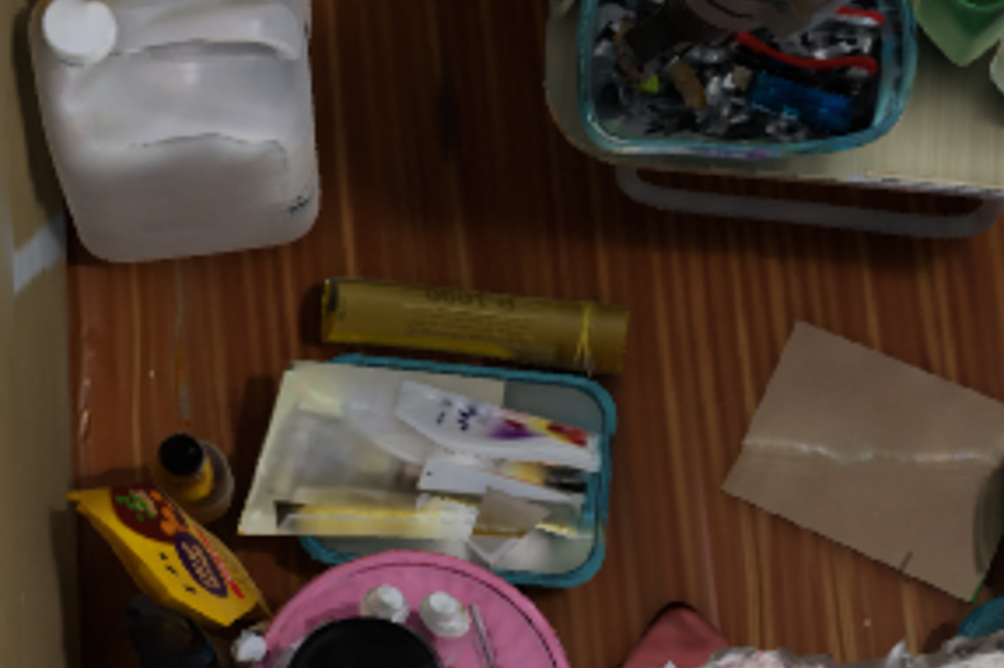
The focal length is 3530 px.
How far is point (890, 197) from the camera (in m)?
2.615
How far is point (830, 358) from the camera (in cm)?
258.1
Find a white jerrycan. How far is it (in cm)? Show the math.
Location: (176, 131)
Opposite edges: (45, 130), (310, 99)
Apparent span = √((310 - 45)² + (130 - 99)²) = 267 px
Real span ≈ 18.1 cm
Depth = focal length · real span / apparent span = 3530 · 18.1 / 267 = 239.3 cm
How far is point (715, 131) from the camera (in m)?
2.307
